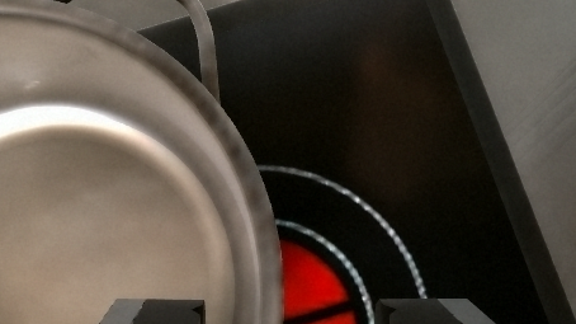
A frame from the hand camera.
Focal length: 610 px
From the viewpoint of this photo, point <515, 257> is 16.7 centimetres away.
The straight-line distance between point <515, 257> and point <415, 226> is 2.8 centimetres.
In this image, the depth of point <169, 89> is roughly 12.4 centimetres.
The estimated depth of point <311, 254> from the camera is 16.4 centimetres.
